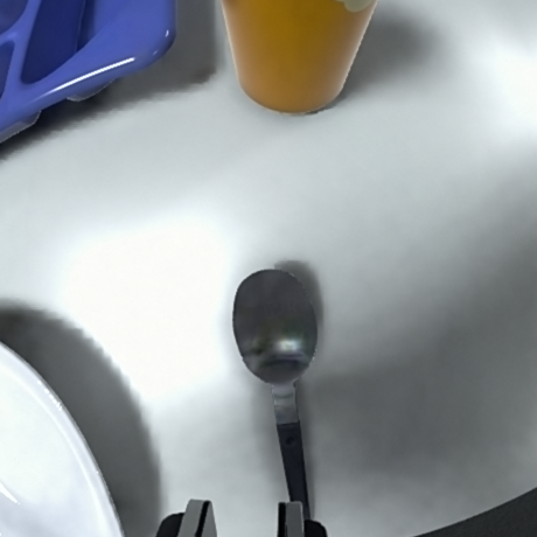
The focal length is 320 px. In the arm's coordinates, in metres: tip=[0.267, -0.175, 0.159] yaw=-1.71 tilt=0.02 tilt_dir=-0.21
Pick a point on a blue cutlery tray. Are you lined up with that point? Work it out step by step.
Blue cutlery tray: at (79, 4)
Going straight down, the gripper lands at: (258, 409)
Error right in the image ≈ -0.131 m
Error up in the image ≈ 0.271 m
Image right, in the arm's axes = (cos(yaw), sin(yaw)) = (cos(-1.71), sin(-1.71)) = (-0.139, -0.990)
Image up, in the arm's axes = (-sin(yaw), cos(yaw)) = (0.990, -0.139)
Move = error right × image right + error up × image up = -0.131 × (-0.139, -0.990) + 0.271 × (0.990, -0.139) = (0.286, 0.092) m
Target = tip + move = (0.267, -0.175) + (0.286, 0.092) = (0.553, -0.083) m
Length of the move = √(0.286² + 0.092²) = 0.300 m
Lined up (within 0.02 m)? 0.300 ≥ 0.02, so no
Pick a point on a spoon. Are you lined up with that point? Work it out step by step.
Spoon: at (283, 344)
Going straight down, the gripper lands at: (258, 409)
Error right in the image ≈ 0.013 m
Error up in the image ≈ 0.036 m
Image right, in the arm's axes = (cos(yaw), sin(yaw)) = (cos(-1.71), sin(-1.71)) = (-0.139, -0.990)
Image up, in the arm's axes = (-sin(yaw), cos(yaw)) = (0.990, -0.139)
Move = error right × image right + error up × image up = 0.013 × (-0.139, -0.990) + 0.036 × (0.990, -0.139) = (0.034, -0.018) m
Target = tip + move = (0.267, -0.175) + (0.034, -0.018) = (0.301, -0.193) m
Length of the move = √(0.034² + (-0.018)²) = 0.038 m
Lined up (within 0.02 m)? 0.038 ≥ 0.02, so no
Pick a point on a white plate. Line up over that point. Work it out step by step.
White plate: at (54, 479)
Going straight down, the gripper lands at: (258, 409)
Error right in the image ≈ -0.152 m
Error up in the image ≈ -0.074 m
Image right, in the arm's axes = (cos(yaw), sin(yaw)) = (cos(-1.71), sin(-1.71)) = (-0.139, -0.990)
Image up, in the arm's axes = (-sin(yaw), cos(yaw)) = (0.990, -0.139)
Move = error right × image right + error up × image up = -0.152 × (-0.139, -0.990) + (-0.074) × (0.990, -0.139) = (-0.052, 0.161) m
Target = tip + move = (0.267, -0.175) + (-0.052, 0.161) = (0.215, -0.014) m
Length of the move = √((-0.052)² + 0.161²) = 0.169 m
Lined up before moving (within 0.02 m)? 0.169 ≥ 0.02, so no
